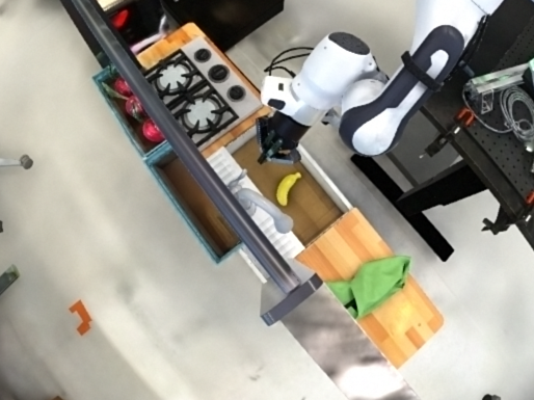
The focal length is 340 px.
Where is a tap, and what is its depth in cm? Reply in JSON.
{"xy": [263, 203], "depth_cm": 60.5}
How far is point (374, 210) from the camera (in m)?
1.387
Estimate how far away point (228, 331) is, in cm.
126.7
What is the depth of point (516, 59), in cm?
73.4
